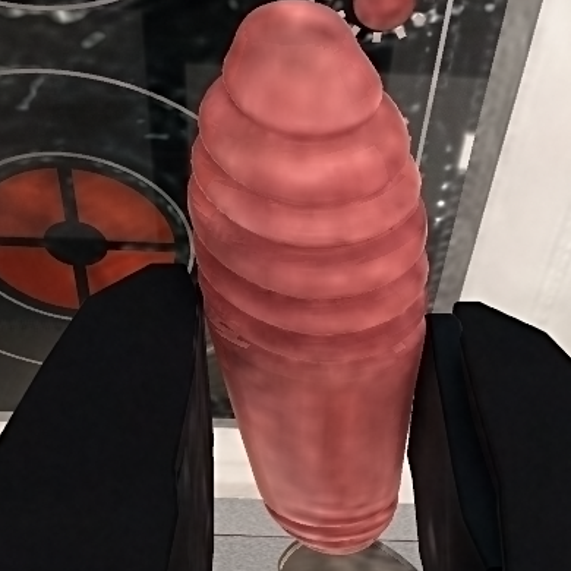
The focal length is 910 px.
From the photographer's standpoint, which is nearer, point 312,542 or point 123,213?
point 312,542

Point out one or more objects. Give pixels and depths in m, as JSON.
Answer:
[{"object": "fork", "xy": [281, 324], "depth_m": 0.081}]

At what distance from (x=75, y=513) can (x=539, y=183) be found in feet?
0.603

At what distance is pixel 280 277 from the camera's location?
0.077 meters

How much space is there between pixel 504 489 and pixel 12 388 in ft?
0.784

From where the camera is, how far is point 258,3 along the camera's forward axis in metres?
0.186

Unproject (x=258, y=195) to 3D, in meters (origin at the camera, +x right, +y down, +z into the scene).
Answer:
(-0.002, -0.007, 0.075)

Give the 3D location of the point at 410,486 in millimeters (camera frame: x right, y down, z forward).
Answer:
(46, 74, 333)

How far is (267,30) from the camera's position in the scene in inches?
2.80

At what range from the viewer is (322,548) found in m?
0.122

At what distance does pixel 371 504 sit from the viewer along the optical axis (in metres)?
0.108

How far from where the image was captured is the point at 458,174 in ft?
0.720

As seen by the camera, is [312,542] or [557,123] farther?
[557,123]

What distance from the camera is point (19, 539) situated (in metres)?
0.065

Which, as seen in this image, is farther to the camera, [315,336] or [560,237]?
[560,237]

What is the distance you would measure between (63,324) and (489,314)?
0.190 meters

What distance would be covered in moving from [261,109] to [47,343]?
0.209 m

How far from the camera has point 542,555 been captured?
0.062 metres
